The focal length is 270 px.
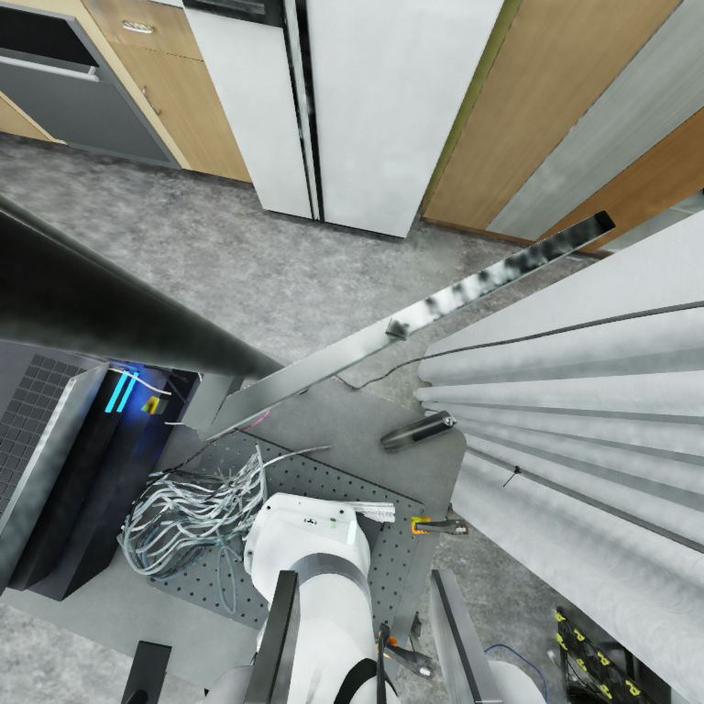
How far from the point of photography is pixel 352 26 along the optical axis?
2.412 feet

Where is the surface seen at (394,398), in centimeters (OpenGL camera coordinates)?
(24.0, -26.1, -154.7)

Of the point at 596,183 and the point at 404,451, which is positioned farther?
the point at 596,183

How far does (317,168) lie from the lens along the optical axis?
1209 millimetres

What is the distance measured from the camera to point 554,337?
616 millimetres

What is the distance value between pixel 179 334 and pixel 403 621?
2.282 ft

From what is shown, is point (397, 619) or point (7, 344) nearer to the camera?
point (7, 344)

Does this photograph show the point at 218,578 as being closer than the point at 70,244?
No

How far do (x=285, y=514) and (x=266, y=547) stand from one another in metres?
0.055

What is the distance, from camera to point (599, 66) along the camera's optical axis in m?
0.817

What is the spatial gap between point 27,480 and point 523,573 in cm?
196.4

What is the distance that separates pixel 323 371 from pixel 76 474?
0.492 metres

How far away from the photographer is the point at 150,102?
1236 millimetres

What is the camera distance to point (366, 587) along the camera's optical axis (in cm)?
38.1

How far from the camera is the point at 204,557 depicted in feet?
1.683

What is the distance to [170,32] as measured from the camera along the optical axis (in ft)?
3.139

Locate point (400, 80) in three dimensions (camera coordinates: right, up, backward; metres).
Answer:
(0.146, 0.826, -0.834)
